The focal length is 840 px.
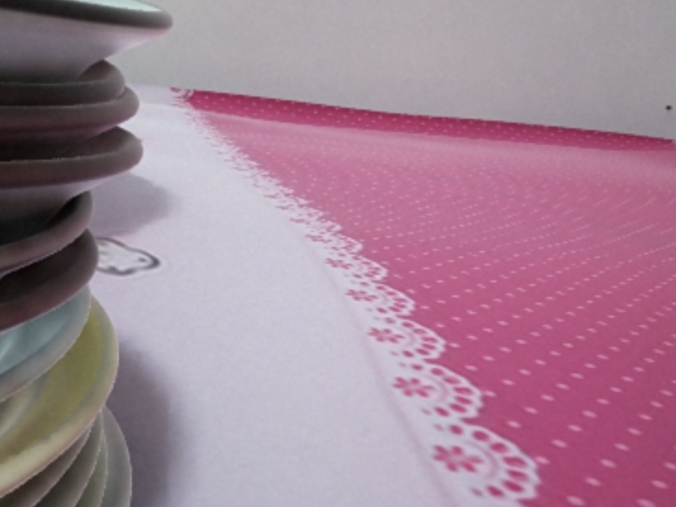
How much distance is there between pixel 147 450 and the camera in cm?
20.6

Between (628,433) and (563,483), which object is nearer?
(563,483)

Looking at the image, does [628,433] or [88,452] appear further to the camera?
[628,433]

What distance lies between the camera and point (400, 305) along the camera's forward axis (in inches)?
12.59

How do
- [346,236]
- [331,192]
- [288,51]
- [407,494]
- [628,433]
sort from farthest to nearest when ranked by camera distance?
[288,51] > [331,192] > [346,236] > [628,433] > [407,494]

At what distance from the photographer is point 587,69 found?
3.782 ft

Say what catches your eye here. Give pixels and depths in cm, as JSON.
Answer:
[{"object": "dark brown plate", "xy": [86, 90], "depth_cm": 13.1}]

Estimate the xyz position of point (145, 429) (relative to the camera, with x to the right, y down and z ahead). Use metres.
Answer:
(-0.050, 0.045, 0.214)

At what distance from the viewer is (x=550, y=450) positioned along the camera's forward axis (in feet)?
0.735

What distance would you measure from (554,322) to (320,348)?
0.365ft

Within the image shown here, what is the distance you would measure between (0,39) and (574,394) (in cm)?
20.8

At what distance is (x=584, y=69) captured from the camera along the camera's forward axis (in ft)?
3.778

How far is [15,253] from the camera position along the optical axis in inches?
4.81

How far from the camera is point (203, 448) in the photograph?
203 millimetres

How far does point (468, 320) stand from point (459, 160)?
21.18 inches

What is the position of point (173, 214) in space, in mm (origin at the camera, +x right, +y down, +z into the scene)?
(-77, -18, 397)

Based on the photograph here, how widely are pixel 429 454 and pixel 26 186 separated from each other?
13.4 centimetres

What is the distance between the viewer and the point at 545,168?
86.1cm
